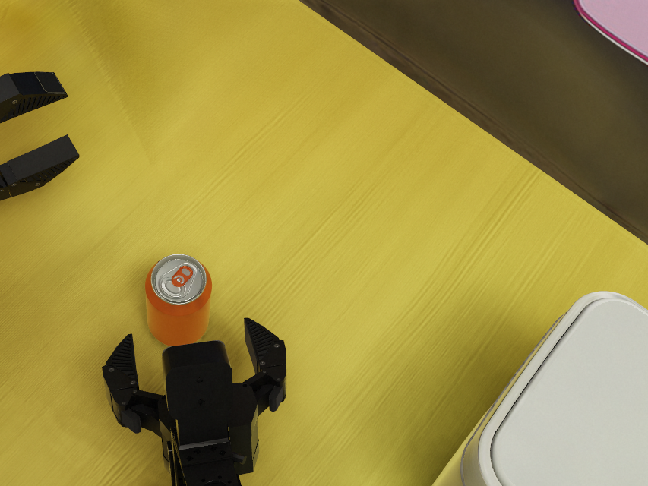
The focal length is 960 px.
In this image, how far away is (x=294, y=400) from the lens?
102.6cm

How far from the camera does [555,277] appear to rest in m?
1.136

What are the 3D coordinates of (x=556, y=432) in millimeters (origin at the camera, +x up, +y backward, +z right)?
(-144, -734, 177)

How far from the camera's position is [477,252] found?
113.6cm

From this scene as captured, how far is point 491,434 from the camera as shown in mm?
732

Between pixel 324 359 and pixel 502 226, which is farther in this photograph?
pixel 502 226

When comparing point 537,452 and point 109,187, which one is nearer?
point 537,452

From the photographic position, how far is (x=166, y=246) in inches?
42.66

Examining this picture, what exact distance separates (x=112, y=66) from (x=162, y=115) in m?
0.094

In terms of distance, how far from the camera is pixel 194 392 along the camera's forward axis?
2.285 feet

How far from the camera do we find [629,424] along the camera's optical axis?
74.5 cm

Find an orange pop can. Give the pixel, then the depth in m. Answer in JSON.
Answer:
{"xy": [179, 276], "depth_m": 0.950}

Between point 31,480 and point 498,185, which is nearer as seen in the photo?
point 31,480

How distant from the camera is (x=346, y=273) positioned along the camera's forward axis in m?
1.100

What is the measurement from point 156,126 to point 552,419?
0.621 meters

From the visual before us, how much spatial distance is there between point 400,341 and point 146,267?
11.58 inches

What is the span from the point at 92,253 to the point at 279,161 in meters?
0.247

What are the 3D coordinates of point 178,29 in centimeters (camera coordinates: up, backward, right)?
(27.1, -121.7, -18.5)
